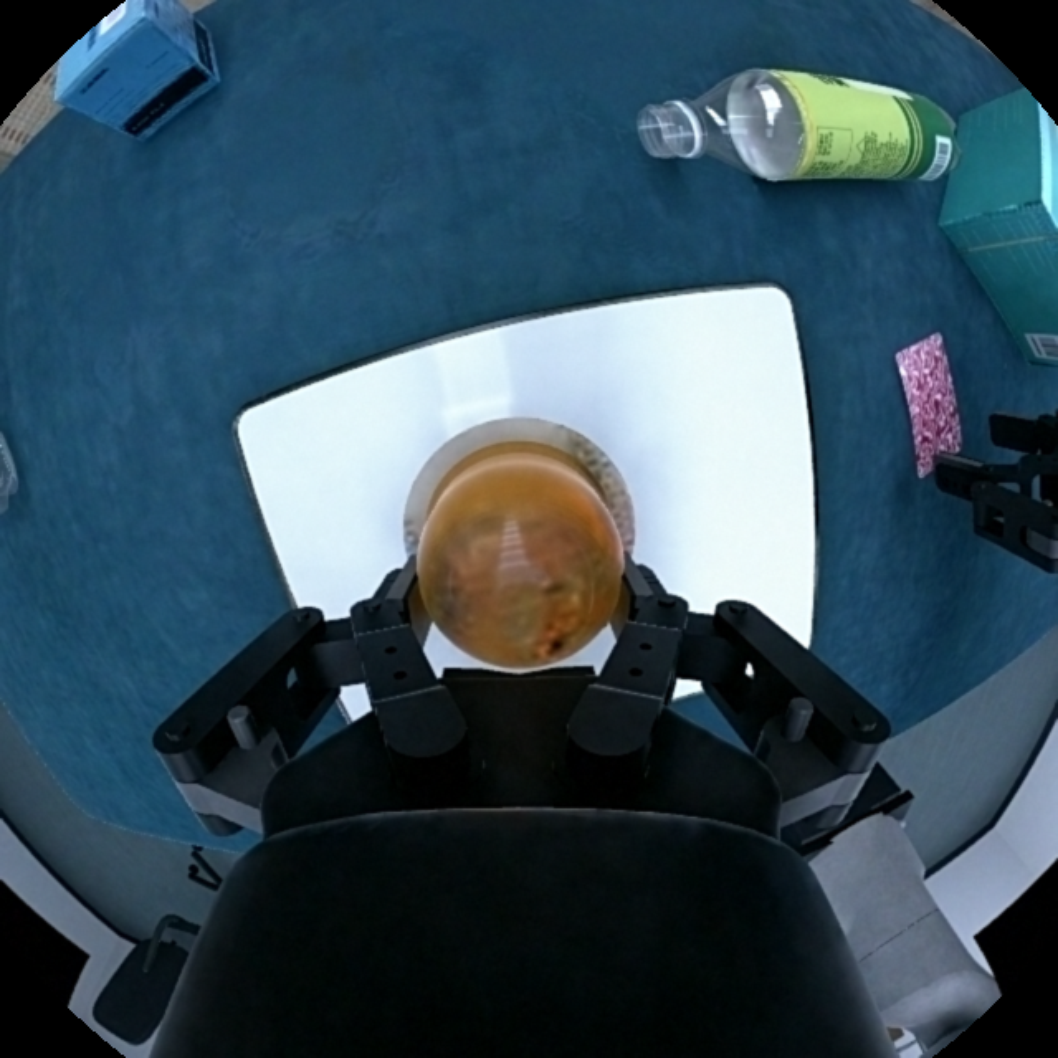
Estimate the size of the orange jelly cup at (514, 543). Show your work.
True span ≈ 8.8 cm
Edge pixels: (405, 543), (634, 543)
Apparent span = 634 - 405 = 229 px
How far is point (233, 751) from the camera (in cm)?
6.8
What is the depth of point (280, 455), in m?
0.200
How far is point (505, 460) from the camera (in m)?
0.144
